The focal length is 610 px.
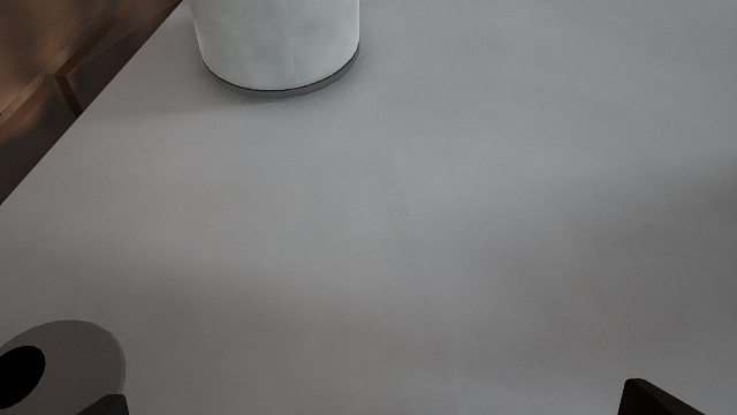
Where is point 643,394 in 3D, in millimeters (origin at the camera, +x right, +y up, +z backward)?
(45, -31, -100)

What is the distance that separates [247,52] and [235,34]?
0.011 meters

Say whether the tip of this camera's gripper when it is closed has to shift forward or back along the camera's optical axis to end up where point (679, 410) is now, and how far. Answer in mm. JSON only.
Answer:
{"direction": "back", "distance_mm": 19}

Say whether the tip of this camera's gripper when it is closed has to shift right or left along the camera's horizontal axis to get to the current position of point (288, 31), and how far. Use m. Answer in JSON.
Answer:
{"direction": "left", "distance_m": 0.041}

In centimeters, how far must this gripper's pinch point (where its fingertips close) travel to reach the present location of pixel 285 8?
22.6

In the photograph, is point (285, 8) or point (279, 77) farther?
point (279, 77)

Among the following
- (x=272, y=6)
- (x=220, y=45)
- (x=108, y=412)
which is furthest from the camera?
(x=220, y=45)

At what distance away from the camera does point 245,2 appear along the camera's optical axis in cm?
28.6

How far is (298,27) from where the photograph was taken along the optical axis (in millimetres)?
299

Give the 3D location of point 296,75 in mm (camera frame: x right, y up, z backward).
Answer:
(-38, 69, -320)

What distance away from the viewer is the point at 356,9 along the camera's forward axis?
32.7cm

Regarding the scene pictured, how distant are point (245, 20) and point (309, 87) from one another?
0.051 m

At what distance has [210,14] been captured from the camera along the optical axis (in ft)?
0.984

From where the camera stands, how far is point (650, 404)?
0.320 ft

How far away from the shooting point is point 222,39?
1.009 feet

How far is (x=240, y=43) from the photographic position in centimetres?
30.5

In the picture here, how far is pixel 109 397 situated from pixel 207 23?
9.45 inches

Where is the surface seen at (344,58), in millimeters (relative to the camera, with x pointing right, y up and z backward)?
(-13, 82, -334)

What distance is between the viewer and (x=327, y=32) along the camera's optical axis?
1.022ft

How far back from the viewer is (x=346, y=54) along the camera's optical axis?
334 millimetres

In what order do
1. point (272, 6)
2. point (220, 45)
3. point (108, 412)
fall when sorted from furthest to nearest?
point (220, 45) → point (272, 6) → point (108, 412)

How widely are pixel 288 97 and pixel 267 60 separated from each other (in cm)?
2.6

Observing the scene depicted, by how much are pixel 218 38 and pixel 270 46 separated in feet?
0.092

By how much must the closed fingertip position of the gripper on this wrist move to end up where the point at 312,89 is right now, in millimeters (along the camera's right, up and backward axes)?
(-31, 102, -220)

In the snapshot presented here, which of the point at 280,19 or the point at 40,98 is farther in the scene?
the point at 40,98

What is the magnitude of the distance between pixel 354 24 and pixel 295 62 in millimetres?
42
